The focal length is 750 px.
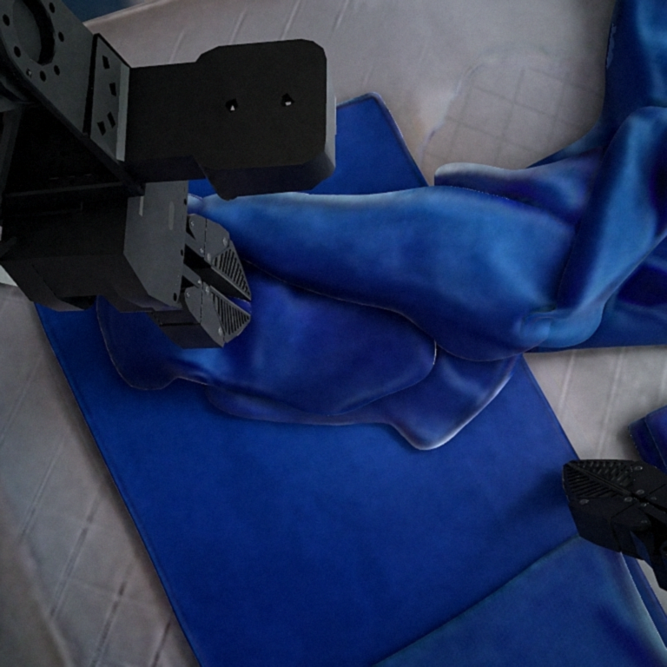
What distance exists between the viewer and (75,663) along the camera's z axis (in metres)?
0.46

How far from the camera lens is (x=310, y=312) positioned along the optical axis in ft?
1.59

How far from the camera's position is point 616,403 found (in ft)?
1.80

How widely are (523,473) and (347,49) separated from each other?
0.35 metres

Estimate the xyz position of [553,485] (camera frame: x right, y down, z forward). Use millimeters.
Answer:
(154, 107, 525)

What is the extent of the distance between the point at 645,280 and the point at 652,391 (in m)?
0.09

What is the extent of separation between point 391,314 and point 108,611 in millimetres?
261

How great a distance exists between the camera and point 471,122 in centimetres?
58.8

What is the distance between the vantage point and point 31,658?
1.491 feet

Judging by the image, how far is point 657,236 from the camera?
0.51m

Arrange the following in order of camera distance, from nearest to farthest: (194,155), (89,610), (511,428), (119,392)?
(194,155) → (89,610) → (119,392) → (511,428)

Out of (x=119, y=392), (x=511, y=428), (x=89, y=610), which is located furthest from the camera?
(x=511, y=428)

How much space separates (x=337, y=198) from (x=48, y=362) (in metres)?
0.22

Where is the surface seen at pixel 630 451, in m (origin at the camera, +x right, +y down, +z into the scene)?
(0.214, 0.085, 0.542)

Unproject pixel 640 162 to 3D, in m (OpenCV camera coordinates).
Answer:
(0.210, -0.117, 0.513)

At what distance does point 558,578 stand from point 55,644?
1.066 feet

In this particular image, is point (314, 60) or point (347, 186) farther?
point (347, 186)

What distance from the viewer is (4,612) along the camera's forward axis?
0.46m

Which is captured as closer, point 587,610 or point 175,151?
point 175,151

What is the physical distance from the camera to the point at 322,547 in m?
0.49

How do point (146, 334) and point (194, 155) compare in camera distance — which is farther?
point (146, 334)

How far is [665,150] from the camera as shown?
51.7 cm

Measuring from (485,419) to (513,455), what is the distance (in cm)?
3.2
